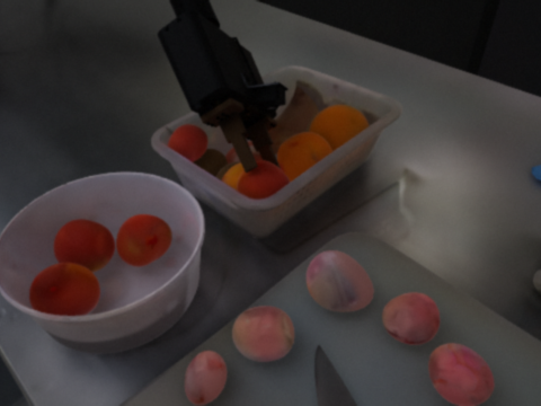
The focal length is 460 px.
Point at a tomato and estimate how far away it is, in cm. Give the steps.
Location: (96, 239)
Opposite edges: (56, 235), (113, 252)
Span in pixels = √((113 - 56)² + (252 - 235)²) = 59 px
True span ≈ 5.7 cm
Distance = focal length × true span / span in pixels = 460 × 5.7 / 59 = 44.4 cm
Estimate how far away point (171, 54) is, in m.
0.449
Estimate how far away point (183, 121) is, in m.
0.555
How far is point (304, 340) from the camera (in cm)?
39.2
